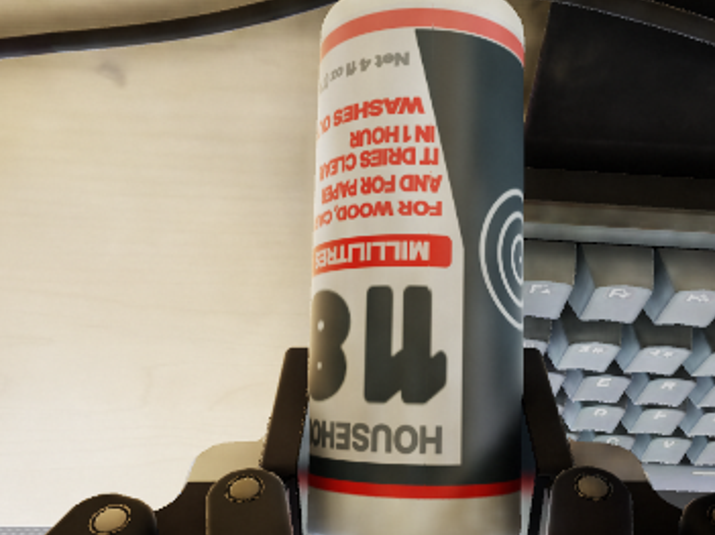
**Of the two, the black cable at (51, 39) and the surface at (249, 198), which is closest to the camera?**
Pretty sure it's the black cable at (51, 39).

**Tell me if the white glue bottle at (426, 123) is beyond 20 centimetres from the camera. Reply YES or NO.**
NO.

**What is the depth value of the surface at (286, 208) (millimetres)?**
It's about 208 millimetres away.

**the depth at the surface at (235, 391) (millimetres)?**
275 millimetres or so.

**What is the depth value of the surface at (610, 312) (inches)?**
Maybe 6.9 inches.

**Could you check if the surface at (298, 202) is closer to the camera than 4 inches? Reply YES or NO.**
NO.

